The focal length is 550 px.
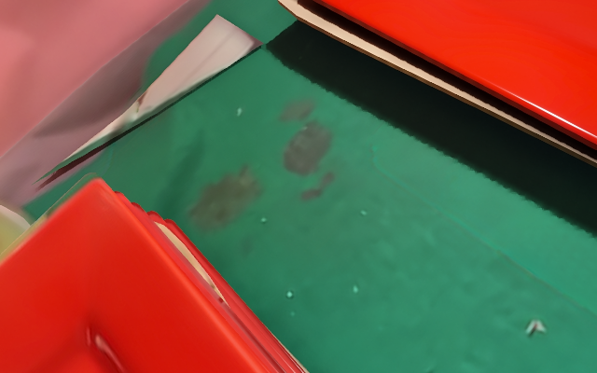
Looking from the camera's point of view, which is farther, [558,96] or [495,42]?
[495,42]

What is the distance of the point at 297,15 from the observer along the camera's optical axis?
28.8 cm

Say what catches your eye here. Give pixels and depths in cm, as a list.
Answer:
- white paper (222, 47): 32.1 cm

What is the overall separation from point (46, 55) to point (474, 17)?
9.74 inches

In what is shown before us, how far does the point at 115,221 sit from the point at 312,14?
6.01 inches

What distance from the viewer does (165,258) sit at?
0.195 metres

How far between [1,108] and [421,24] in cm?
25.0

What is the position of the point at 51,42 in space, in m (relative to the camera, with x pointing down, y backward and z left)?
(-0.087, -0.329, 0.149)

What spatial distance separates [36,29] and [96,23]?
34 mm

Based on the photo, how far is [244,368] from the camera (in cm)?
16.9

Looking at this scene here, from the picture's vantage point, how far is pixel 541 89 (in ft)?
0.749

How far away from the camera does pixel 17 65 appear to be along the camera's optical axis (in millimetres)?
325

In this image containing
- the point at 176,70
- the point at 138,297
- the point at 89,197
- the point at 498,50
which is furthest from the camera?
the point at 176,70

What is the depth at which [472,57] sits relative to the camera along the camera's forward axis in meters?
0.244

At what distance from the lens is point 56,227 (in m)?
0.216

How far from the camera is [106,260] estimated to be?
20.6cm

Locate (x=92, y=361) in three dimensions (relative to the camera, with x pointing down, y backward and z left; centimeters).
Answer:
(6.4, -20.1, 7.6)
